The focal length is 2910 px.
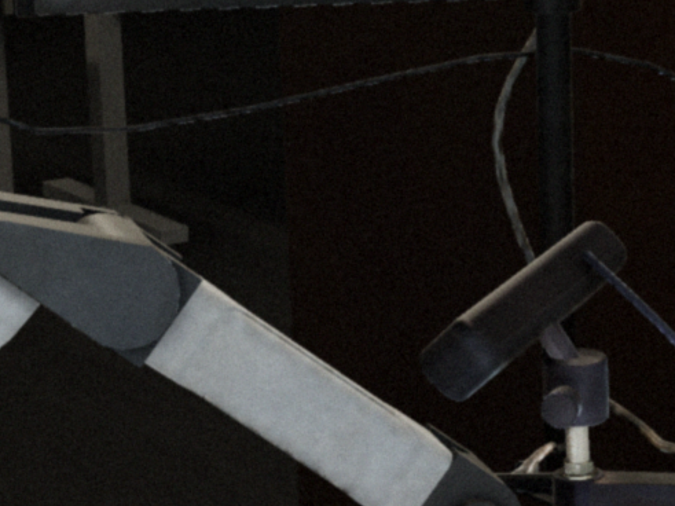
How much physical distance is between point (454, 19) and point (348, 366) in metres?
0.474

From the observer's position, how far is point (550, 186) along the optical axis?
2107 millimetres

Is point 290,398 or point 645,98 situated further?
point 645,98

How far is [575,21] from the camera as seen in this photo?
8.896 feet

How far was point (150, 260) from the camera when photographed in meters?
1.636

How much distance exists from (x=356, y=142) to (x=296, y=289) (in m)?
0.241

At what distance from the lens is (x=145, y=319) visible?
1.643m

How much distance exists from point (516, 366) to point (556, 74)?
2.755ft

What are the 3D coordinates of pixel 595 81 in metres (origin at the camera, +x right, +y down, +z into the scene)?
(0.240, -0.159, 2.721)

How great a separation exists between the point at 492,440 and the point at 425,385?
0.425ft

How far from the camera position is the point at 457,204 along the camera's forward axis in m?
2.941

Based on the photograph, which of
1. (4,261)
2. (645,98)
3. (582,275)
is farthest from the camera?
(645,98)

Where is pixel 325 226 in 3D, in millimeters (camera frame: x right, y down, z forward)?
(-14, -29, 3186)

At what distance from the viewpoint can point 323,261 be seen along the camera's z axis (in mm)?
3201

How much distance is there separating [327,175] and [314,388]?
147.0cm

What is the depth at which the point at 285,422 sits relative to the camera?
5.586 ft

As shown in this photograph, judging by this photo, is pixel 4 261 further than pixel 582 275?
Yes

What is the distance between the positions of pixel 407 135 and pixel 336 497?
1.561 feet

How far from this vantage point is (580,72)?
8.912 feet

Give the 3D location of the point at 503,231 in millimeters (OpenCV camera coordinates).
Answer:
(164, -21, 2873)

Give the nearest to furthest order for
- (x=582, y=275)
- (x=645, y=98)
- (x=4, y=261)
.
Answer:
1. (x=582, y=275)
2. (x=4, y=261)
3. (x=645, y=98)

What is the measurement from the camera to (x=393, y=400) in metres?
3.114
